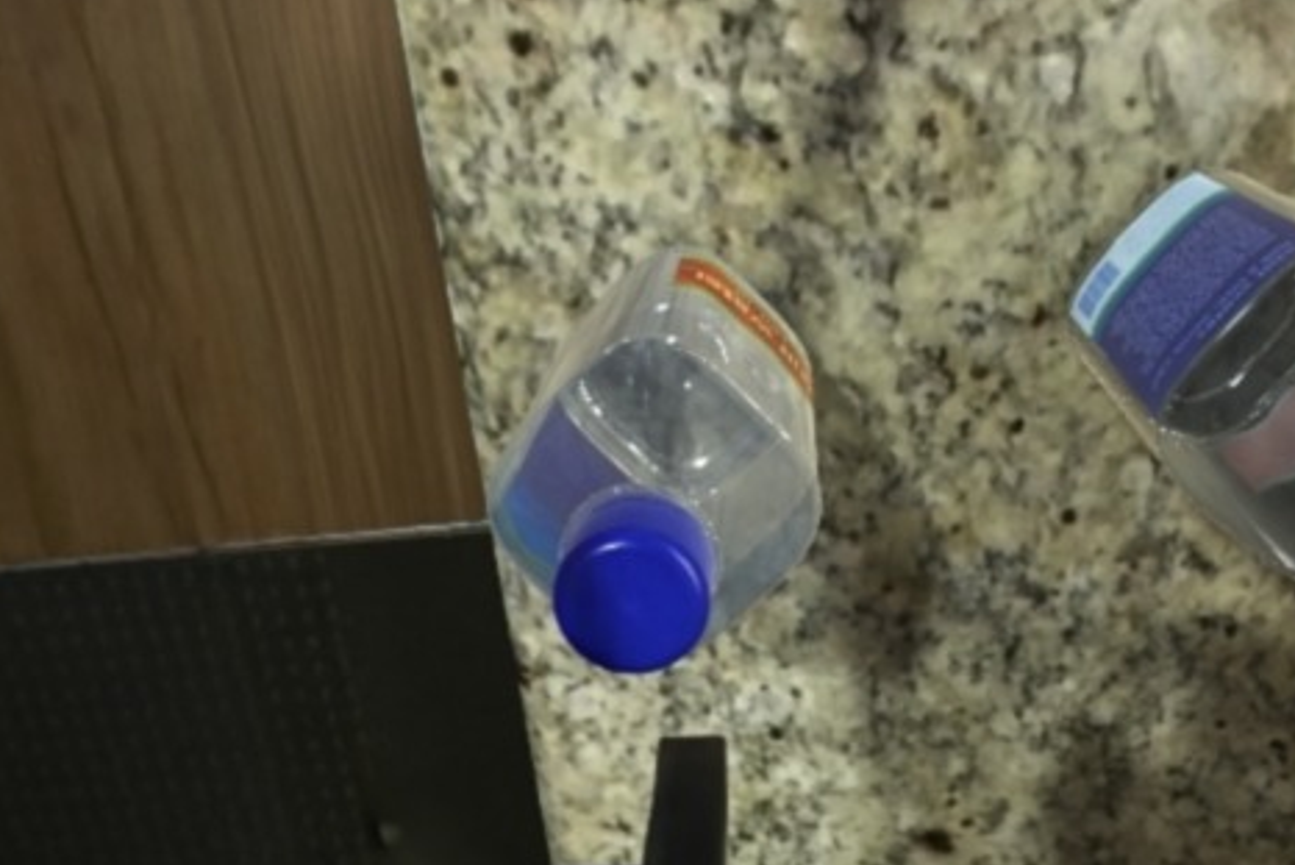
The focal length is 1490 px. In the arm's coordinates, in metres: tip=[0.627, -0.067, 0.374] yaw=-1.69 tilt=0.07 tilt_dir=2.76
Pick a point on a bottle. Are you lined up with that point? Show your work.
Bottle: pixel (643, 413)
Spot straight below the gripper: (870, 288)
Gap right in the picture ≈ -0.054 m
Gap up in the picture ≈ 0.003 m
Picture right, in the arm's axes = (cos(yaw), sin(yaw)) = (cos(-1.69), sin(-1.69)) = (-0.119, -0.993)
Picture up, in the arm's axes = (-sin(yaw), cos(yaw)) = (0.993, -0.119)
Move = gap right * picture right + gap up * picture up = -0.054 * (-0.119, -0.993) + 0.003 * (0.993, -0.119) = (0.009, 0.053) m
Goal = tip + move = (0.627, -0.067) + (0.009, 0.053) = (0.636, -0.014) m
Distance to move = sqrt(0.009^2 + 0.053^2) = 0.054 m
Lined up (within 0.02 m)? 0.054 >= 0.02, so no
